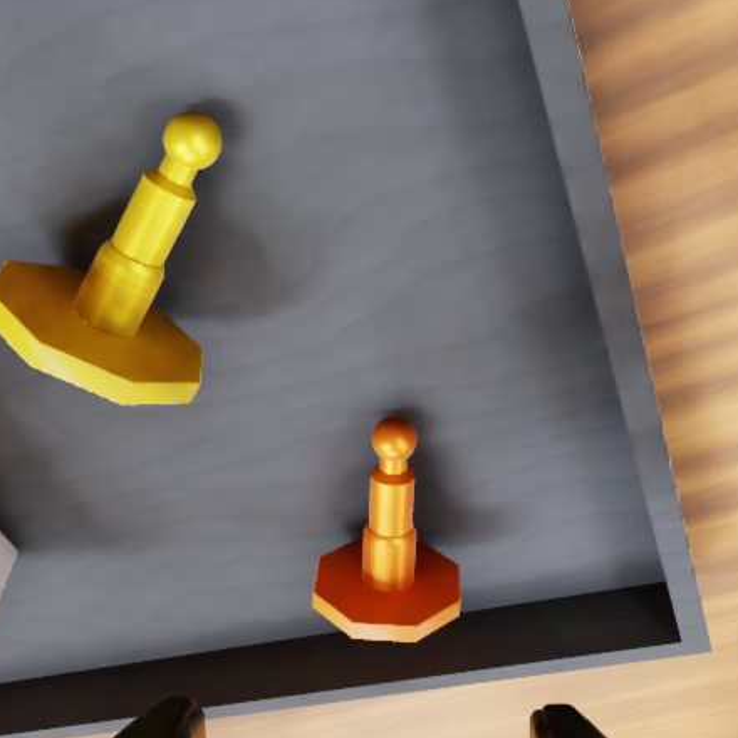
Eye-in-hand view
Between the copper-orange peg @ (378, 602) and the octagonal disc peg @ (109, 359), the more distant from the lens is the copper-orange peg.
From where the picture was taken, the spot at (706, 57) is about 10.1 cm away.
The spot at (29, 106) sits 10.5 cm from the camera.
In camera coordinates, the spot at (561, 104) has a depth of 8.9 cm.
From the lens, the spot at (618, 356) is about 10.8 cm away.
